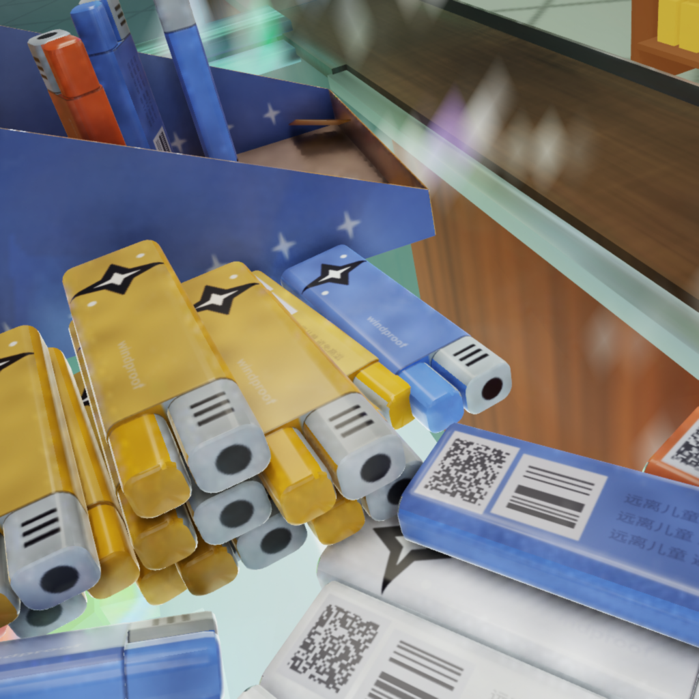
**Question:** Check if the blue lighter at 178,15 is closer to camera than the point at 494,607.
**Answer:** No.

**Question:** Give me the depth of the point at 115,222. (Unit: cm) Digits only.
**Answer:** 22.5

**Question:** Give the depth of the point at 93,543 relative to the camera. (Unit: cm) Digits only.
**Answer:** 13.8

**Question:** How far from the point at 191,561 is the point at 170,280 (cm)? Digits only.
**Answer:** 6.3

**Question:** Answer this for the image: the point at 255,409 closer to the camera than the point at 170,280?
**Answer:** Yes.

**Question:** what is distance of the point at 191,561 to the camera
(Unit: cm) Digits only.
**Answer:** 13.8

